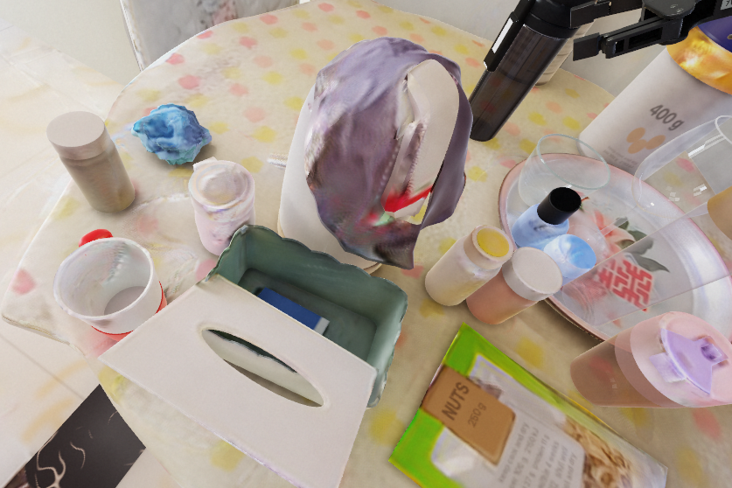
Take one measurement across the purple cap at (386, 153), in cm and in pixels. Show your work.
True size ≈ 17.6 cm
Edge pixels: (367, 259), (407, 39)
Size in pixels = √((407 − 367)² + (259 − 39)²) = 224 px
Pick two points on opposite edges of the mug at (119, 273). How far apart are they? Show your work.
True size ≈ 7.4 cm
Edge pixels: (90, 325), (137, 243)
Size in pixels = √((137 − 90)² + (325 − 243)²) = 95 px
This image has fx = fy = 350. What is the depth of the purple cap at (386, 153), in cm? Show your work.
Depth = focal length × true size / size in pixels = 350 × 17.6 / 224 = 27.5 cm
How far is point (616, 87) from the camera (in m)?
0.733
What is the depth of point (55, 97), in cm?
153.1
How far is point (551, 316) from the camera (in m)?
0.431
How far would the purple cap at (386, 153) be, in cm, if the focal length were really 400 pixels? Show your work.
Depth = focal length × true size / size in pixels = 400 × 17.6 / 224 = 31.4 cm
